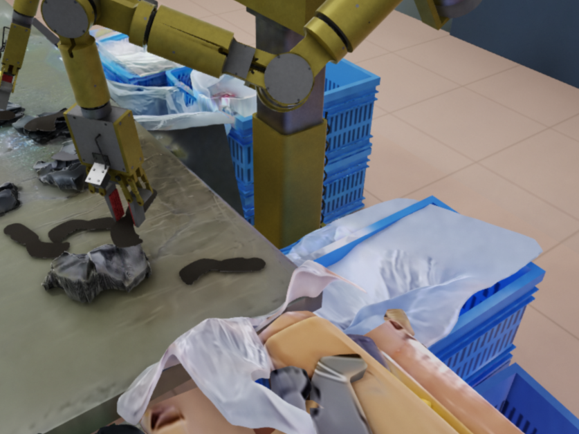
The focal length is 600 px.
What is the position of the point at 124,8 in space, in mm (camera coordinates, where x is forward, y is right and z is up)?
(811, -219, 277)

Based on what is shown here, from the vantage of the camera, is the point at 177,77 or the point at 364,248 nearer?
the point at 364,248

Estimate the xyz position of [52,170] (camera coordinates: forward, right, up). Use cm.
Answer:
(130.3, -50.5, 10.0)

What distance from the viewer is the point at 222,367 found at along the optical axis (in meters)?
0.768

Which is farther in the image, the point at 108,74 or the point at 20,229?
the point at 108,74

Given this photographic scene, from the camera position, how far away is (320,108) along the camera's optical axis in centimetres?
145.9

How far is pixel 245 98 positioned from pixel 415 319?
1085 millimetres

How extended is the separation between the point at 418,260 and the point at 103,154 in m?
0.790

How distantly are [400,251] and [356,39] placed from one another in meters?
0.646

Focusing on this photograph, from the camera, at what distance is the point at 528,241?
137.8 centimetres

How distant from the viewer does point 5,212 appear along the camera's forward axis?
3.935 feet

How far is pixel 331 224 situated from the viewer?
4.778 ft

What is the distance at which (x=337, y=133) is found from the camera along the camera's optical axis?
222.9 centimetres

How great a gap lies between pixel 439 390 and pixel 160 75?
1585 millimetres

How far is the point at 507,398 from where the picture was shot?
57.60 inches

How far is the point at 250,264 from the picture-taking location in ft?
3.549

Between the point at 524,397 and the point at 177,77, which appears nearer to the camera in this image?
the point at 524,397
